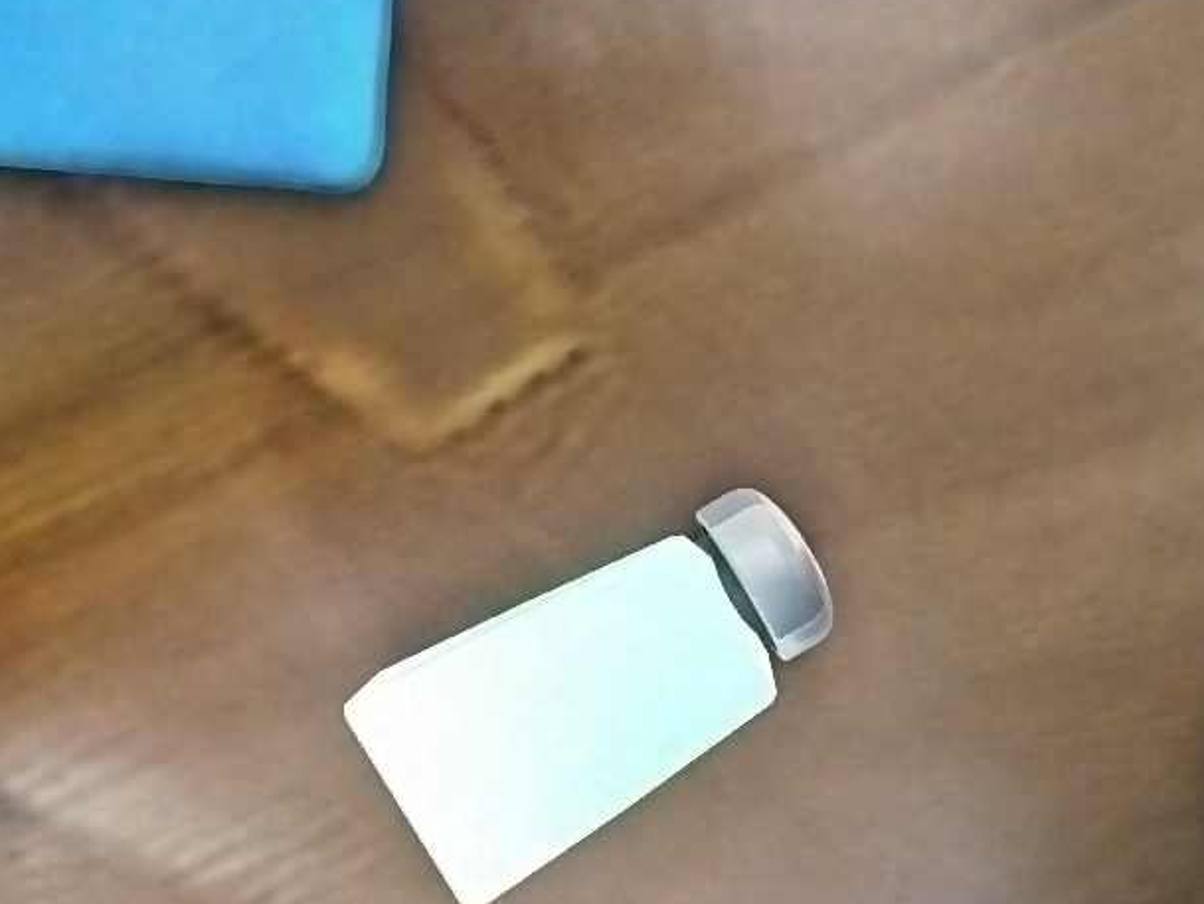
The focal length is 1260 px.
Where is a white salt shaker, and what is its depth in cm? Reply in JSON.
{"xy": [473, 762], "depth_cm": 18.4}
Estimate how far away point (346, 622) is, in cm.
21.6
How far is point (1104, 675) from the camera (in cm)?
21.6
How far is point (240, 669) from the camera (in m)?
0.217
